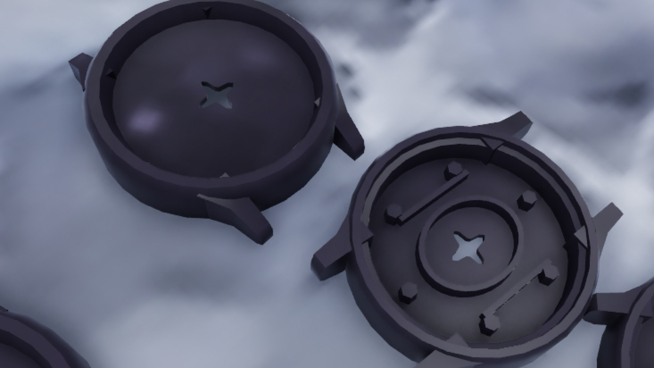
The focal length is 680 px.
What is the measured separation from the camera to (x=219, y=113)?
0.447 feet

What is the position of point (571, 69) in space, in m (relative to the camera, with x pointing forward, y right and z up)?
(0.154, 0.057, 0.027)

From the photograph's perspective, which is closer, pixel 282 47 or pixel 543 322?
pixel 543 322

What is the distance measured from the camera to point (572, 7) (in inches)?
6.39

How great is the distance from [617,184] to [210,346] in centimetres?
8.9

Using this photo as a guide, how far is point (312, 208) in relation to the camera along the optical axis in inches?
5.29

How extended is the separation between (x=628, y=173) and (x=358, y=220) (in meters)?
0.063

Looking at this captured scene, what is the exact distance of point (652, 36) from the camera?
160 mm

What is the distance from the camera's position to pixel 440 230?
130mm

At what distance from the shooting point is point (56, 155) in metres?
0.139

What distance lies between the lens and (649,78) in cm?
15.4

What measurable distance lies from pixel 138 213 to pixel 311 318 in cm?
3.9

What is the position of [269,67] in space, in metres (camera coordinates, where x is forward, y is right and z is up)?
(0.142, -0.012, 0.024)

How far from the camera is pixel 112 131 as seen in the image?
0.129 m

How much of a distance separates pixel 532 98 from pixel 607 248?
0.038 metres
